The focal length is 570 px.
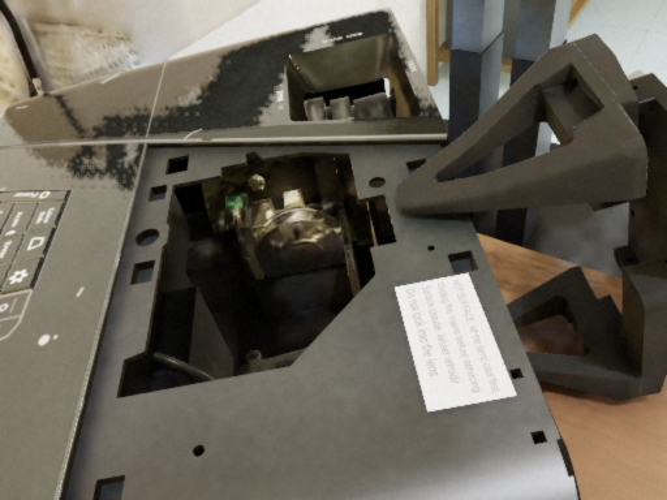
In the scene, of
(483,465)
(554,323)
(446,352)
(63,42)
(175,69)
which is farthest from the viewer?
(63,42)

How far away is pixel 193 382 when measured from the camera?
215mm

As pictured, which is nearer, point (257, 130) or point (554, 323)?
point (257, 130)

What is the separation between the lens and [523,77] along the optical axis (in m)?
0.208

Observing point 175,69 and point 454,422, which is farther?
point 175,69

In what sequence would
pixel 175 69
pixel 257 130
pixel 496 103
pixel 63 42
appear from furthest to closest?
pixel 63 42 → pixel 175 69 → pixel 257 130 → pixel 496 103

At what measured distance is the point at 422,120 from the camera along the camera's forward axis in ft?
0.782

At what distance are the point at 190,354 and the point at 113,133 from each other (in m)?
0.129

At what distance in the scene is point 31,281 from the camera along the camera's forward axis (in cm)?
21.2

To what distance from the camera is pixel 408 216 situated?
0.207m

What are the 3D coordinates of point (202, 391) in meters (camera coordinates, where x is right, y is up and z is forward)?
(-0.039, -0.042, 0.169)

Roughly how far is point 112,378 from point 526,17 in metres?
0.744

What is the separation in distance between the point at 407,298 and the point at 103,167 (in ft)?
0.527

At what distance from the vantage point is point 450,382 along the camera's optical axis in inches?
6.18

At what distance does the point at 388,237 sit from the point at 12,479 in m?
0.232

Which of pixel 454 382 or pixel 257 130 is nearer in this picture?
pixel 454 382

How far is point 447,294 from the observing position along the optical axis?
0.586ft

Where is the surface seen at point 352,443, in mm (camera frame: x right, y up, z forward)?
(5, -50, 150)

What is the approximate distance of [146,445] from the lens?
6.28 inches

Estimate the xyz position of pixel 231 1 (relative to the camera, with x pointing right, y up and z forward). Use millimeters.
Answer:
(-154, 375, 866)

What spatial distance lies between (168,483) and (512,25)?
1.826 metres

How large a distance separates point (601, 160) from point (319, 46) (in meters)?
0.183

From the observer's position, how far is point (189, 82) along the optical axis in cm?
30.5
